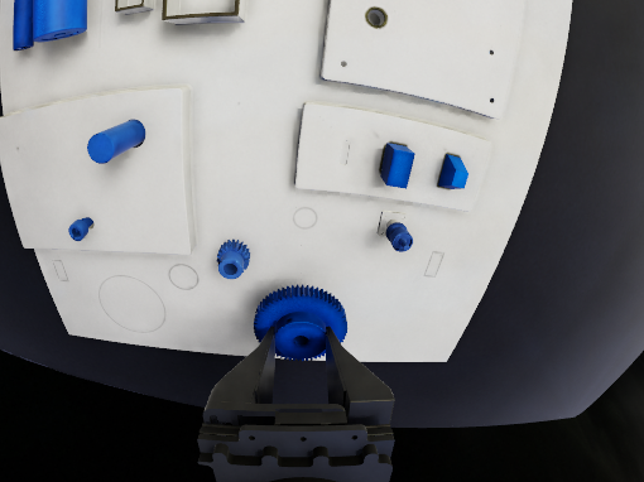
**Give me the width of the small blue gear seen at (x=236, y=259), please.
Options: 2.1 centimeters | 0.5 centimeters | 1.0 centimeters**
2.1 centimeters

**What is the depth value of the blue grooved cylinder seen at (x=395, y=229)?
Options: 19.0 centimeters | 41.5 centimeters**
19.0 centimeters

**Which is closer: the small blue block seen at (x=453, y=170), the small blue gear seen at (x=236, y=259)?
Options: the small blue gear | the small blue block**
the small blue block

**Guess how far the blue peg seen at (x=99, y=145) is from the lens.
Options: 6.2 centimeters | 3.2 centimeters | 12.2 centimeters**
12.2 centimeters

